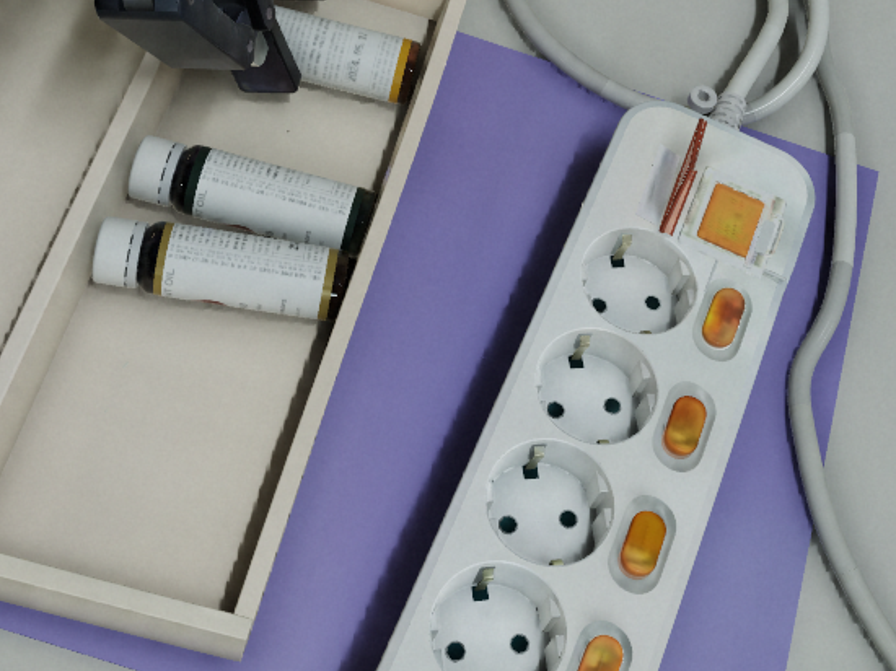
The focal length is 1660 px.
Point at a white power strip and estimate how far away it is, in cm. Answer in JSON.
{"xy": [683, 282], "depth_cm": 56.1}
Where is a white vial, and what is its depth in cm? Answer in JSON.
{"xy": [342, 51], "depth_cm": 58.5}
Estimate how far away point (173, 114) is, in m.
0.58
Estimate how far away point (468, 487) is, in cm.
49.1
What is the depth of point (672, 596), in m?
0.49
